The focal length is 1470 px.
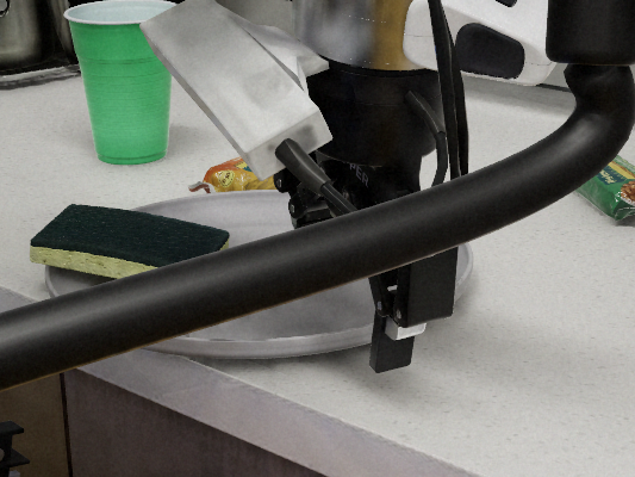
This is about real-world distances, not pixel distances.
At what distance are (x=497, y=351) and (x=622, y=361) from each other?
2.68 inches

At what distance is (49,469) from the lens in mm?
1007

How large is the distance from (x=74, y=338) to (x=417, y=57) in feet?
1.270

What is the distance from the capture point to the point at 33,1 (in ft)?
4.728

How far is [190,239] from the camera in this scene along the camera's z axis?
3.032ft

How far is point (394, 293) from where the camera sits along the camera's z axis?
2.391 ft

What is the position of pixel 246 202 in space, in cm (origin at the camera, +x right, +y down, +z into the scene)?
(-5.1, -2.6, 103.7)

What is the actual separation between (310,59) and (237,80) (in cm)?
3.9

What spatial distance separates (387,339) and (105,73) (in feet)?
1.536

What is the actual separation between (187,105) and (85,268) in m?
0.462

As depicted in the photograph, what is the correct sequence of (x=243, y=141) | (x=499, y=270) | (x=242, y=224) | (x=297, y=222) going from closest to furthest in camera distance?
1. (x=243, y=141)
2. (x=297, y=222)
3. (x=499, y=270)
4. (x=242, y=224)

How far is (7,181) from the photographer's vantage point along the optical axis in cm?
113.3

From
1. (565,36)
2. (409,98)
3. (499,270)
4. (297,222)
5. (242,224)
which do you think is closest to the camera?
(565,36)

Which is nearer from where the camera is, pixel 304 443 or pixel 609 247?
pixel 304 443

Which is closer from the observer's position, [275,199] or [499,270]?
[499,270]

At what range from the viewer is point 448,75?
1.648ft

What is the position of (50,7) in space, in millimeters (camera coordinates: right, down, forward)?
(-263, -227, 1443)

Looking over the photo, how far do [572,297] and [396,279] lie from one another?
7.33 inches

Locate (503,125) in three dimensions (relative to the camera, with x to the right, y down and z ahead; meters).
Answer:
(0.158, -0.096, 1.252)

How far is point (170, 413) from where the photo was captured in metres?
0.895

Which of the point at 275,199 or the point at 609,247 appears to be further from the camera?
the point at 275,199

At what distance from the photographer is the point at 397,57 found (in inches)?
26.32

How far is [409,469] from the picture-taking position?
2.364 ft
